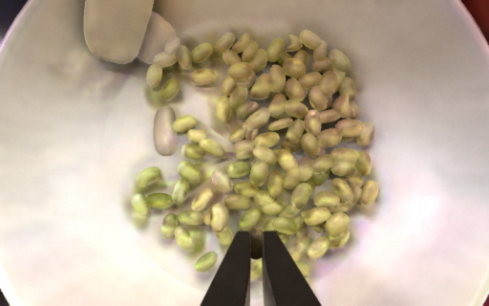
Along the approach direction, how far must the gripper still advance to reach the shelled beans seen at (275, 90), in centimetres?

7 centimetres

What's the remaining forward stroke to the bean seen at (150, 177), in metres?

0.05 metres

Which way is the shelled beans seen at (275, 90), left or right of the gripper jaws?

Right

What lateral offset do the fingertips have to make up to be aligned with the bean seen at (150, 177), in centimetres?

Left by 5 centimetres

